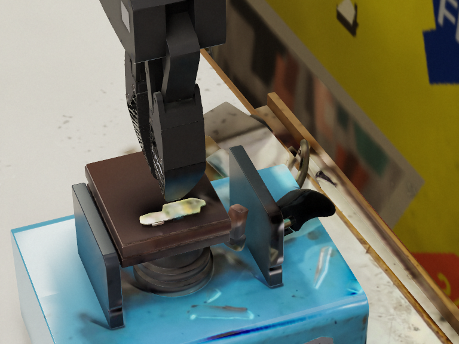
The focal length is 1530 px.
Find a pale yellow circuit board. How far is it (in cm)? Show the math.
Pixel: (178, 208)
Edges: (139, 220), (205, 203)
Apparent size = √((205 - 139)² + (220 - 203)²) = 68 px
Actual size ≈ 4.4 cm
Distance = focal length · actual size / apparent size = 1530 · 4.4 / 68 = 99.0 cm
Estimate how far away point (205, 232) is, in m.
0.982
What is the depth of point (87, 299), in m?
1.025
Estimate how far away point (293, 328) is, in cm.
101.2
